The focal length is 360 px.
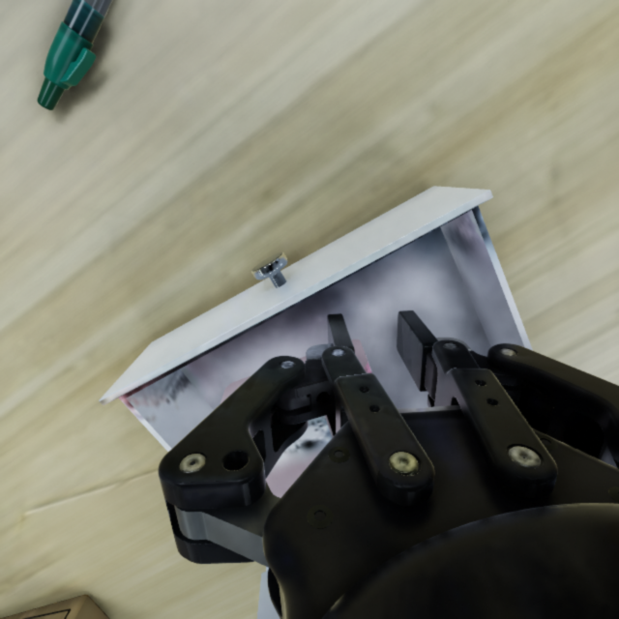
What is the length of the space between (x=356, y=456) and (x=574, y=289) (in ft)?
0.563

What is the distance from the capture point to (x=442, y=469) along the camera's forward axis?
0.080 m

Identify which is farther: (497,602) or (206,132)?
(206,132)

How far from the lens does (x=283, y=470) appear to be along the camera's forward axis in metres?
0.178

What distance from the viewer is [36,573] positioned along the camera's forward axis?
25.4 centimetres

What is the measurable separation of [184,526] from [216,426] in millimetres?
23

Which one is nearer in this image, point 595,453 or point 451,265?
point 595,453

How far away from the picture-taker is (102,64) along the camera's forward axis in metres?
0.147

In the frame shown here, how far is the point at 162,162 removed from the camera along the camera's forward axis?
0.160 meters

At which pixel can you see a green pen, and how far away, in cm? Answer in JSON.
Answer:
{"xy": [74, 43], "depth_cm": 13.5}

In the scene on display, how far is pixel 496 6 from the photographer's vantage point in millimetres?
143

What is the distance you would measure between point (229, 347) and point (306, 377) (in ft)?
0.245

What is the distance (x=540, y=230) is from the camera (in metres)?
0.177

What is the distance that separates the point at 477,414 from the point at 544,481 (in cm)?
2.0

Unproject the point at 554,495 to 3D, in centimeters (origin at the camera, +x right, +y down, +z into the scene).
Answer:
(5.0, 3.8, 7.3)

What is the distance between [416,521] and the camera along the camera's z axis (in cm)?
6.8

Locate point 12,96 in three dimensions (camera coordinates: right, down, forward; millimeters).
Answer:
(-125, -90, 150)

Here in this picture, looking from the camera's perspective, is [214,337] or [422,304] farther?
[422,304]
